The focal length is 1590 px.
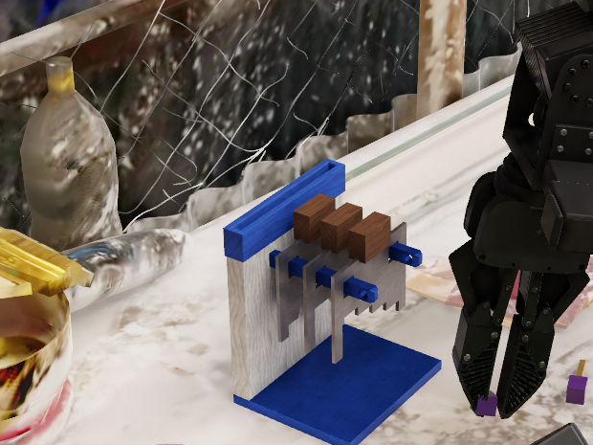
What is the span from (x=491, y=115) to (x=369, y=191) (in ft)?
0.69

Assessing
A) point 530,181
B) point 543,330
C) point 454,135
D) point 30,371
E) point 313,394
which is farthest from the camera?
point 454,135

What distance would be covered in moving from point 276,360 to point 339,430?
8.5 cm

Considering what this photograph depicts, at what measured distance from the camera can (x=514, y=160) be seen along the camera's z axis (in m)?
1.05

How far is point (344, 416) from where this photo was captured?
1.21 m

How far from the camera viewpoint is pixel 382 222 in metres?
1.17

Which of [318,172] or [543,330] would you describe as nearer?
[543,330]

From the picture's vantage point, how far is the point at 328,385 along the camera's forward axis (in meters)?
1.24

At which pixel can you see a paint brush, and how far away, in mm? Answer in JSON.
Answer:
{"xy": [15, 267], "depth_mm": 1233}

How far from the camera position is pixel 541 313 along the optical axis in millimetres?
1079

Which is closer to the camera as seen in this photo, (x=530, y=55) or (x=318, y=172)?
(x=530, y=55)

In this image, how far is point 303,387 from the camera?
1243 millimetres

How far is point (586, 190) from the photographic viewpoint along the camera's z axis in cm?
95.7

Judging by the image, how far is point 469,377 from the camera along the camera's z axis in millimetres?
1094

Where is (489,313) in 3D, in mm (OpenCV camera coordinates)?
(130, 61, 1076)

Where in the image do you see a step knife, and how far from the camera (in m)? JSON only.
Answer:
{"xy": [370, 254], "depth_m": 1.163}

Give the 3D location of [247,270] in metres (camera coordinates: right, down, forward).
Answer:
(-0.036, 0.035, 1.174)

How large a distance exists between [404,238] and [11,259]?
306 millimetres

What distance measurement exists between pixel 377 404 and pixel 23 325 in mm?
291

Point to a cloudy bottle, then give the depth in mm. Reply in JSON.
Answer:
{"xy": [76, 183], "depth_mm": 1349}
